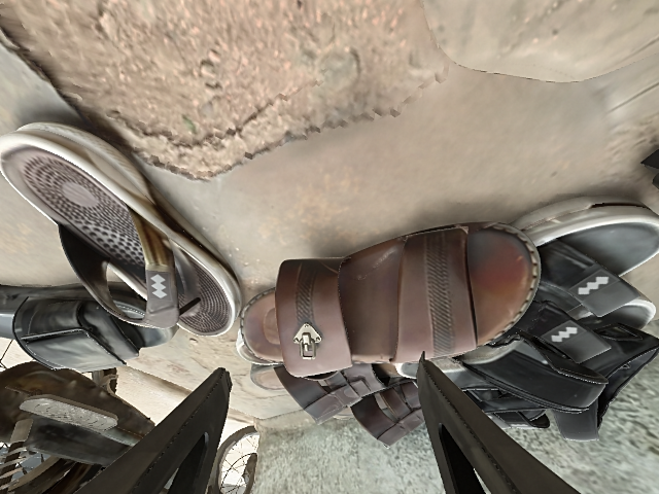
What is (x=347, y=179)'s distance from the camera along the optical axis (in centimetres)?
20.5

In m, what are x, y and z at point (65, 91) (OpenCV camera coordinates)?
(-0.192, -0.113, 0.170)

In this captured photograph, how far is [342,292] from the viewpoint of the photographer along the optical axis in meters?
0.245

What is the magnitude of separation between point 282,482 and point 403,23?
79.7 cm

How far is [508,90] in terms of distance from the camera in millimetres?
162

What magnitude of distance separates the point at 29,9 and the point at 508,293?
15.53 inches

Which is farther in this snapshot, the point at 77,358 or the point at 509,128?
the point at 77,358

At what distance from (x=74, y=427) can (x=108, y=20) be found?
118.4 centimetres

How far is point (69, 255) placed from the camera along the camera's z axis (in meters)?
0.203

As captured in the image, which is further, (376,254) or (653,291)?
(653,291)

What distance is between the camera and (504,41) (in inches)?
5.73

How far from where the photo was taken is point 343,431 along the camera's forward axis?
51.8cm

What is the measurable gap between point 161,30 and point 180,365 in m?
0.499

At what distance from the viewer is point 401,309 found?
0.617 ft

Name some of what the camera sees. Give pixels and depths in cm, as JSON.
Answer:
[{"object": "brown white flip flop", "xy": [117, 211], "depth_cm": 20.4}, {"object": "brown sandal", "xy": [354, 305], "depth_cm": 23.9}]

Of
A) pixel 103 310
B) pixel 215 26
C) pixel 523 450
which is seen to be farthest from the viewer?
pixel 103 310

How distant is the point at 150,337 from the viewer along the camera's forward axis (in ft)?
1.085

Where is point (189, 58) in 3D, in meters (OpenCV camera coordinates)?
(-0.104, -0.141, 0.174)
